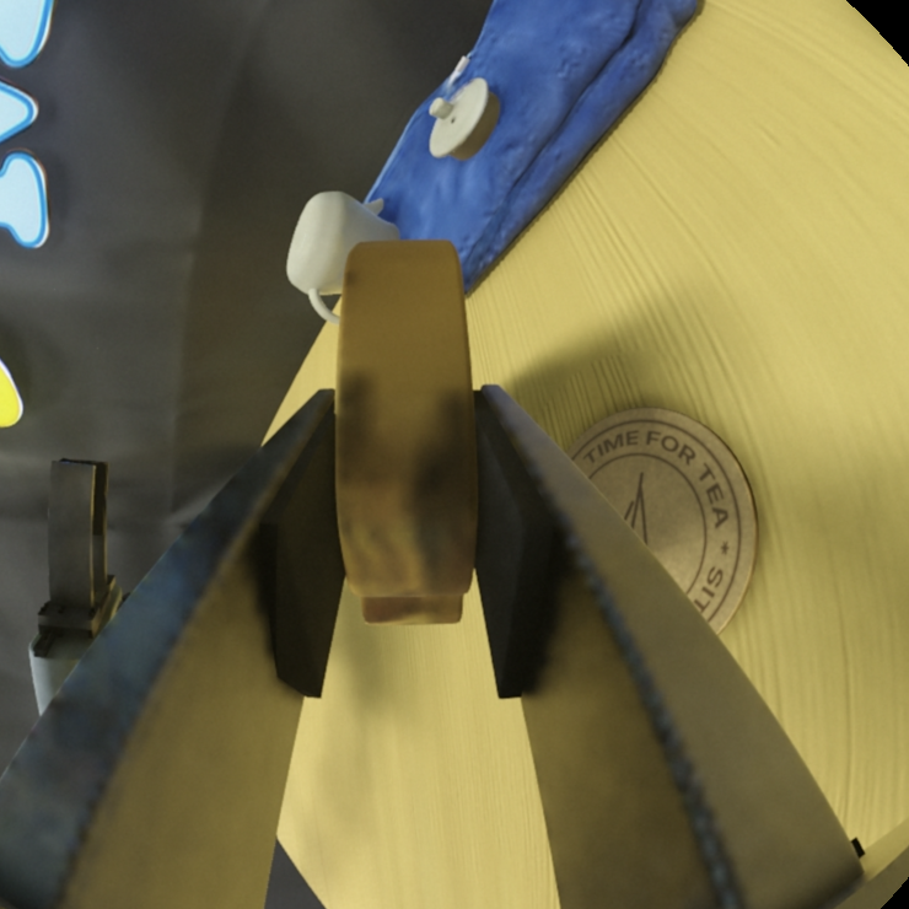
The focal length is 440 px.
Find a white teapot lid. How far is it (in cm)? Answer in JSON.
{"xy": [458, 134], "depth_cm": 20.4}
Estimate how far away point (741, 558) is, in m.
0.108
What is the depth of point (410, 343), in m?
0.075
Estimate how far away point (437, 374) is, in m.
0.074
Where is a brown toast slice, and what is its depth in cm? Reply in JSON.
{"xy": [388, 565], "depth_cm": 7.7}
